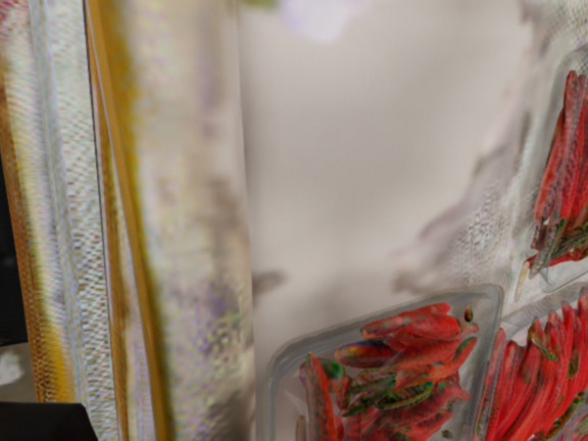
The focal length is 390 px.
The estimated depth of the surface at 360,65 from the camera is 0.121 meters.
From where the picture was taken, the surface at 244,253 is about 0.095 meters away.
A string stretched from the surface at 360,65 to the surface at 21,260 would measure 0.228 meters.
